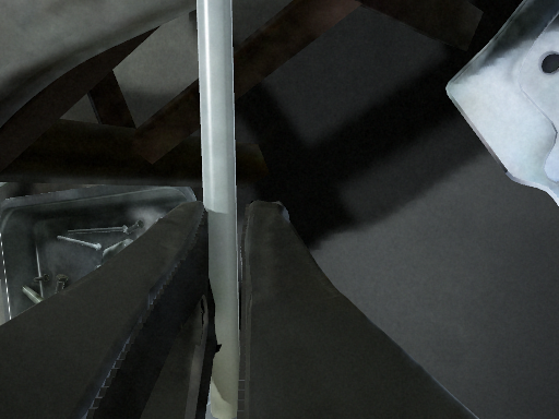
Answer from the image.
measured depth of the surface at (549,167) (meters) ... 0.27
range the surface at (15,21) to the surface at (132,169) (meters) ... 0.20
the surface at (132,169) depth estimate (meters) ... 0.37
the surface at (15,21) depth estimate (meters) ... 0.17
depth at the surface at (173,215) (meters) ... 0.09
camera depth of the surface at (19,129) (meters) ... 0.23
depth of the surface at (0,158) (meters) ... 0.25
